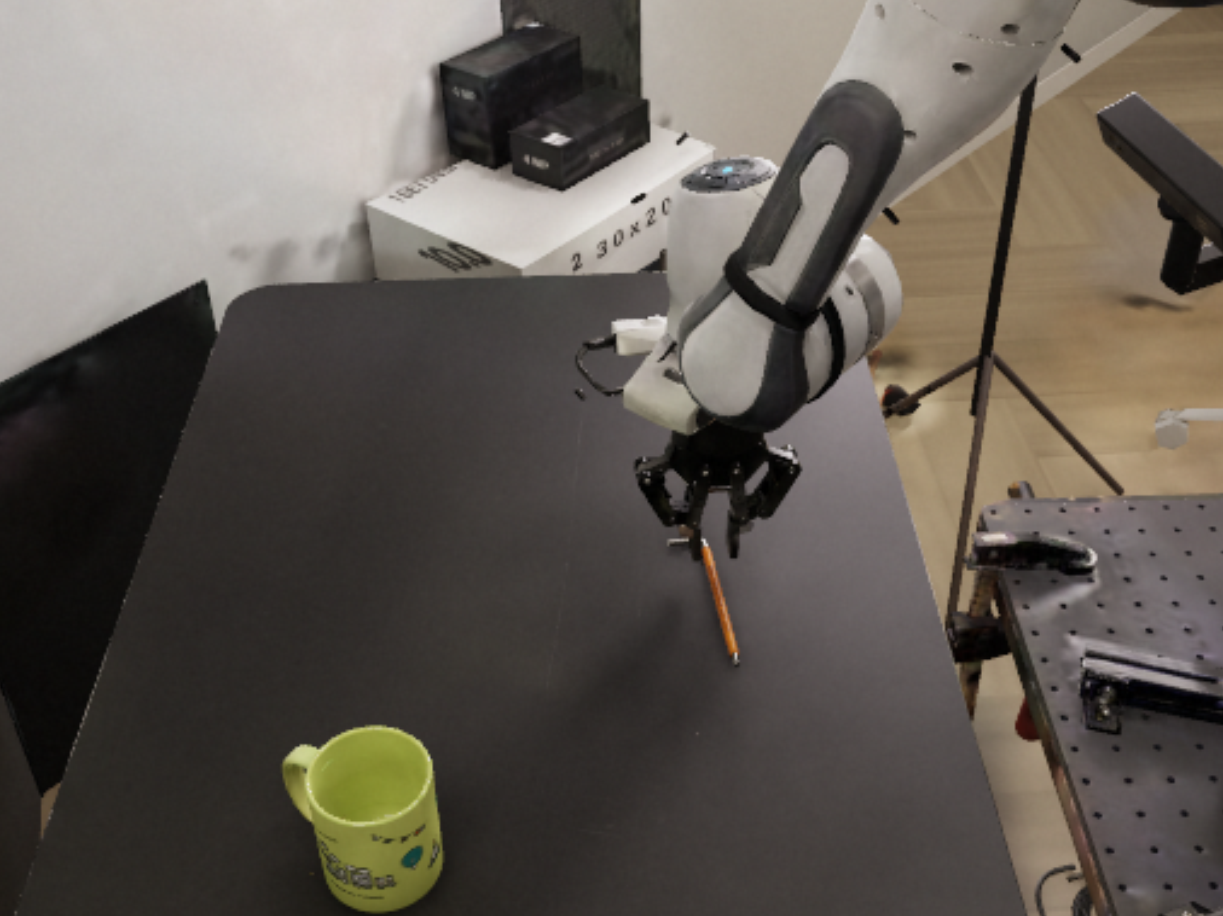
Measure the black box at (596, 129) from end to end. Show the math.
Real size: about 23.3 cm
Edge pixels: (512, 173), (650, 102)
Size in pixels = sqrt((650 - 512)^2 + (173 - 102)^2) = 155 px
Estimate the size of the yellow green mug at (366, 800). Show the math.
Real size: about 12.6 cm
Edge pixels: (344, 732), (403, 908)
Size in pixels = sqrt((403 - 344)^2 + (908 - 732)^2) = 186 px
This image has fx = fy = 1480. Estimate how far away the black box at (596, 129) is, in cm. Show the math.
Distance = focal length * real size / size in pixels = 1480 * 23.3 / 155 = 222.5 cm
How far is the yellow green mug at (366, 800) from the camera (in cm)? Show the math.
Distance = focal length * real size / size in pixels = 1480 * 12.6 / 186 = 100.3 cm
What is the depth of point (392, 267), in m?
2.144
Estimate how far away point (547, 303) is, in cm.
164.8
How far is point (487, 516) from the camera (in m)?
1.356
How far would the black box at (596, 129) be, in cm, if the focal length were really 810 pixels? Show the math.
Distance = focal length * real size / size in pixels = 810 * 23.3 / 155 = 121.8 cm
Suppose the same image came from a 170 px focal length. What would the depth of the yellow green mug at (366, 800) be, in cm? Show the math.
Distance = focal length * real size / size in pixels = 170 * 12.6 / 186 = 11.5 cm
